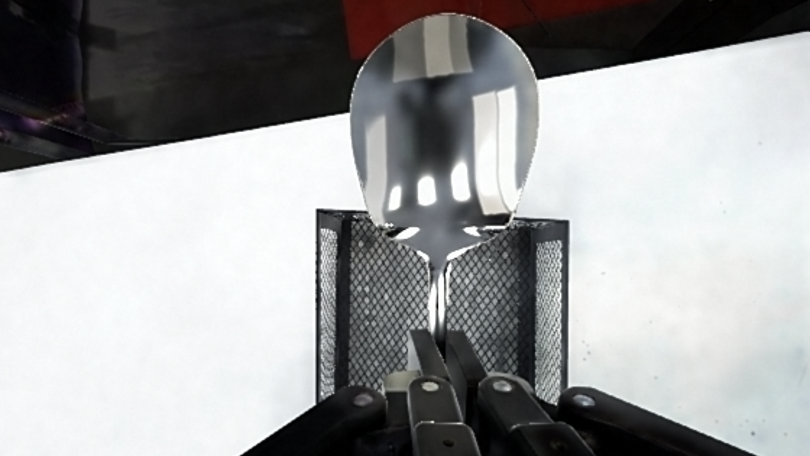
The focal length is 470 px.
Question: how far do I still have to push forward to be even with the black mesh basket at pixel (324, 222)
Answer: roughly 53 mm

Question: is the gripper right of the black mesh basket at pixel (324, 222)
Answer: yes

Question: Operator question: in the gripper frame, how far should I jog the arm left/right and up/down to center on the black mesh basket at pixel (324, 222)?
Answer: left 42 mm, up 38 mm

